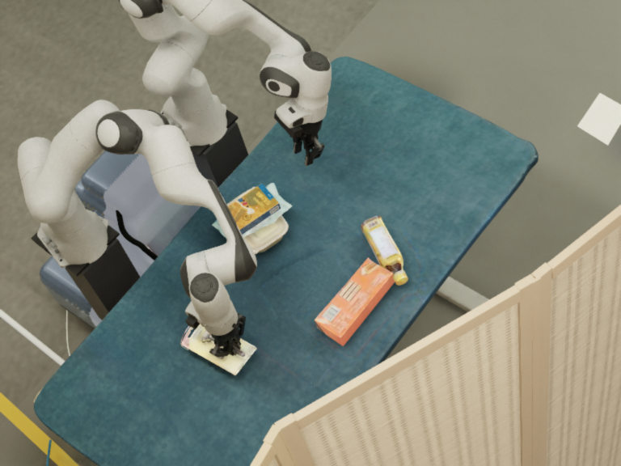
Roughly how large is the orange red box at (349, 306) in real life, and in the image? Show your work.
Actual size ≈ 23.2 cm
Edge pixels: (327, 334), (381, 266)
Apparent size = √((381 − 327)² + (334 − 266)²) = 87 px
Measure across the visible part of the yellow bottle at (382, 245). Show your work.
Actual size ≈ 6.2 cm
Edge pixels: (372, 251), (393, 240)
Apparent size = √((393 − 372)² + (251 − 240)²) = 24 px
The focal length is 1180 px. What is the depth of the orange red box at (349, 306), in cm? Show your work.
Depth = focal length × actual size ÷ apparent size = 1180 × 23.2 ÷ 87 = 314.7 cm
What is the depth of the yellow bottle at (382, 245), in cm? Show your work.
Depth = focal length × actual size ÷ apparent size = 1180 × 6.2 ÷ 24 = 304.8 cm
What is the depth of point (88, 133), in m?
2.947
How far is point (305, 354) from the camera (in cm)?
308.5
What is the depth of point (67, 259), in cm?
332.2
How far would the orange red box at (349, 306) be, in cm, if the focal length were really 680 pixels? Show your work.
Depth = focal length × actual size ÷ apparent size = 680 × 23.2 ÷ 87 = 181.3 cm
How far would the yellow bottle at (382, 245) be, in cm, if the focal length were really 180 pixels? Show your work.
Depth = focal length × actual size ÷ apparent size = 180 × 6.2 ÷ 24 = 46.5 cm
